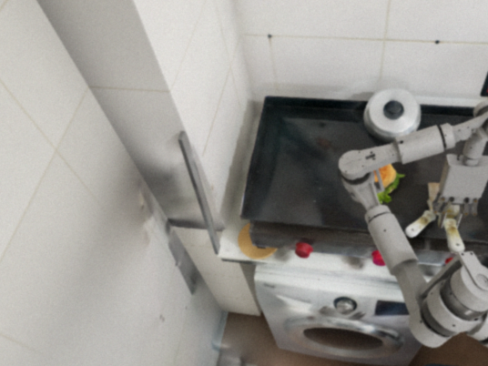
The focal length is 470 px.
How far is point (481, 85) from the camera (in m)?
1.513
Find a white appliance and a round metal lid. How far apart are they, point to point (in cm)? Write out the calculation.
White appliance: pixel (337, 330), depth ≈ 167.8 cm
Round metal lid: pixel (389, 120), depth ≈ 142.5 cm
Offset in the image plane ≈ 71.1 cm
Depth offset = 167.8 - 142.5 = 25.3 cm
Distance = sqrt(offset in the image plane^2 + depth offset^2) = sqrt(71.1^2 + 25.3^2) = 75.5 cm
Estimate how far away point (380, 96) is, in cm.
144.6
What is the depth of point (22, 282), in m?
0.905
